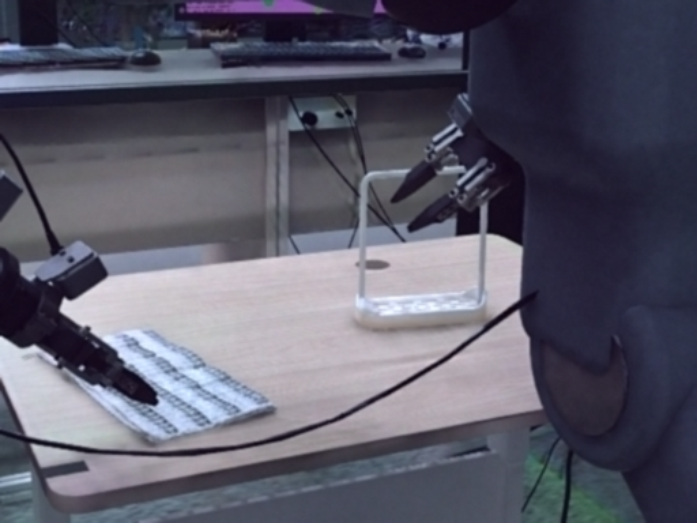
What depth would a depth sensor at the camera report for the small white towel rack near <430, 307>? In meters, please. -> 1.44m
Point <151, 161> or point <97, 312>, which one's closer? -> point <97, 312>
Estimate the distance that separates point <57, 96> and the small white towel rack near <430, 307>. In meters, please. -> 0.97m
